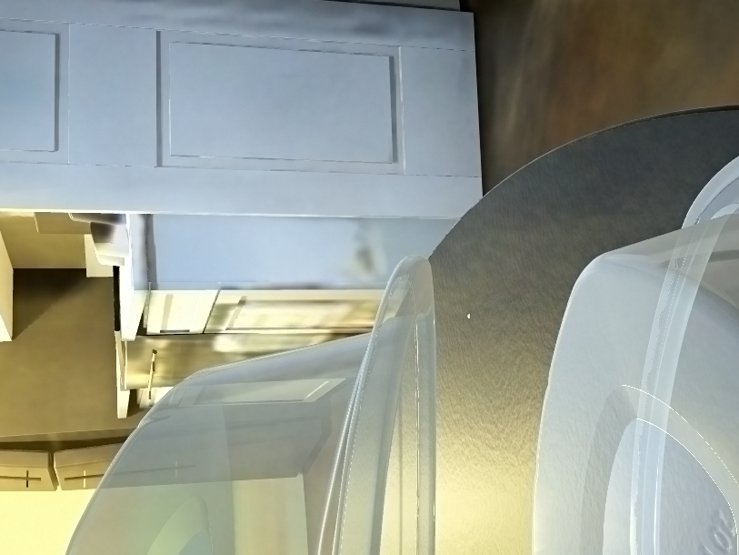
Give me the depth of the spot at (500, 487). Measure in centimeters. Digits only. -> 45.5
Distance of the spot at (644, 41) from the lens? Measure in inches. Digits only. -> 69.6
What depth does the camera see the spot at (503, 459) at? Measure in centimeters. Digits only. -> 45.1
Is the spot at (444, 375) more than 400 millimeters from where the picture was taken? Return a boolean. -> true
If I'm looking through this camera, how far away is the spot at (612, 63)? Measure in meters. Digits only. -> 1.887
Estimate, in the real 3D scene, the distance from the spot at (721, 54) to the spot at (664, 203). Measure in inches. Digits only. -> 53.3
